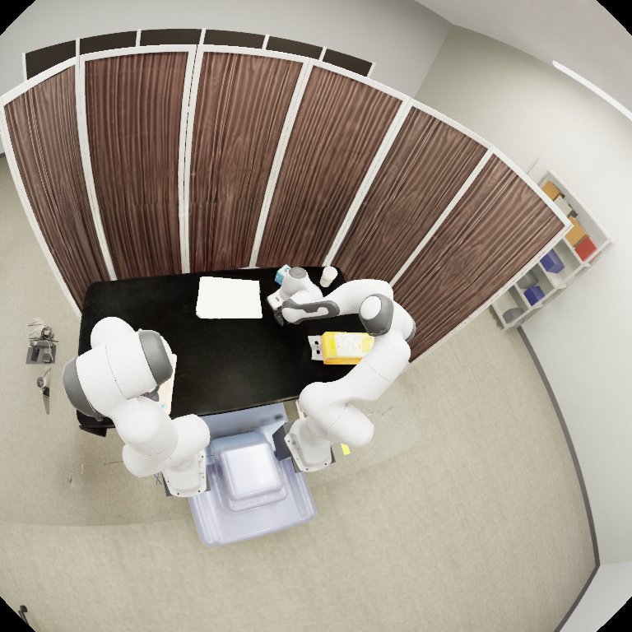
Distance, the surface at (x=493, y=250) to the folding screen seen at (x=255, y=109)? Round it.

134 cm

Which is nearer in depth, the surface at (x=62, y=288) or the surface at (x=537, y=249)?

the surface at (x=62, y=288)

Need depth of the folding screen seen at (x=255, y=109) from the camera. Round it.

110 cm

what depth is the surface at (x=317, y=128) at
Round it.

123 cm

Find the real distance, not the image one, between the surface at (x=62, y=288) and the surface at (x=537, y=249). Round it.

209 cm

